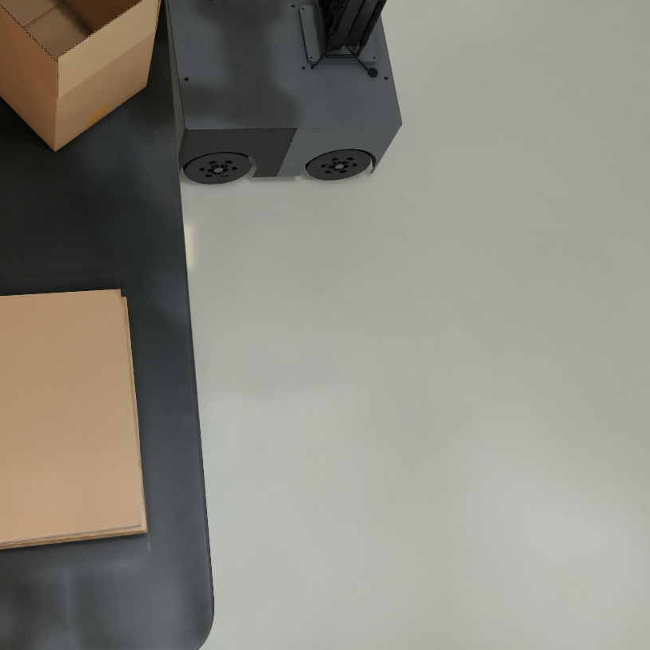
Estimate how far from the lens the point at (194, 70) is.
A. 4.16 meters
B. 1.90 meters
C. 2.81 meters
D. 6.15 meters
C.

nearer the camera? the point at (366, 117) or the point at (91, 350)
A. the point at (91, 350)
B. the point at (366, 117)
A.

Could you estimate how far the point at (69, 490) is from the camera?
A. 0.87 meters
B. 1.89 meters
C. 0.19 meters
D. 0.40 meters
B.

What's the depth to the flat cardboard blank at (133, 398)?
A. 6.53 meters
B. 1.99 meters
C. 3.60 meters
D. 1.10 meters
B.

I want to know how far the point at (61, 396) is from the camera.
A. 1.10 meters
B. 3.44 meters
C. 1.94 meters
D. 6.08 meters
C.

From this vantage point, how far off is the point at (203, 133)?
A. 14.77 meters
B. 2.77 meters
C. 8.46 meters
D. 4.84 meters
B.

I'd like the distance from the camera to the point at (145, 77).
A. 2.20 meters
B. 4.68 meters
A.

